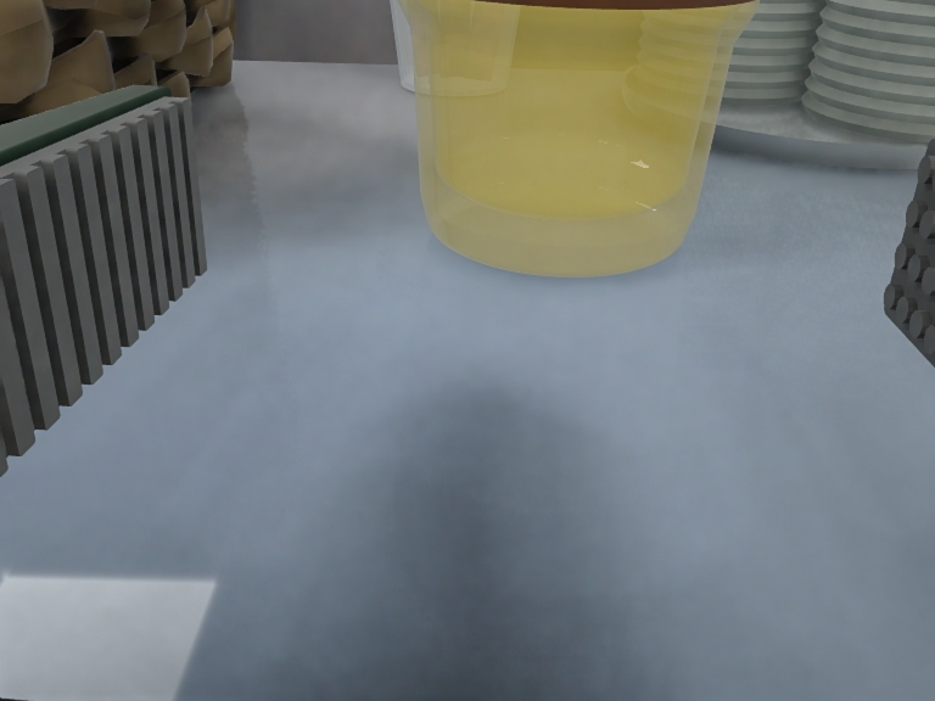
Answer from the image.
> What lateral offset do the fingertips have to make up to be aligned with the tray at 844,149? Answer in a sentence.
In the left-right direction, the tray is displaced from the claw by 95 mm right.
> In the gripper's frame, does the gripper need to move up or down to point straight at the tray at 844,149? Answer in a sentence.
To aim directly at the tray at 844,149, the end effector must shift, in its own frame, down.
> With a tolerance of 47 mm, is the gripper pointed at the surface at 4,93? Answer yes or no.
no
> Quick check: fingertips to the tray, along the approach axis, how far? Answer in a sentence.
The gripper's remaining advance to be level with the tray is 157 mm.
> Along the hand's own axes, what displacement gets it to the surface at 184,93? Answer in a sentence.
In the end effector's own frame, reaching the surface at 184,93 takes a move of 114 mm left, 16 mm down and 163 mm forward.
